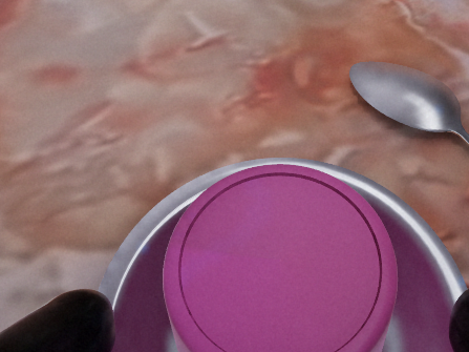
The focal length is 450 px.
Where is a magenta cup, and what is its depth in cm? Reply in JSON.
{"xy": [311, 275], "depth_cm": 10.2}
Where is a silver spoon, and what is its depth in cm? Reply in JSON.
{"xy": [392, 90], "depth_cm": 24.3}
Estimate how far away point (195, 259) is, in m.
0.10
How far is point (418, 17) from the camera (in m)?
0.30
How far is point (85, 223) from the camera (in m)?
0.21
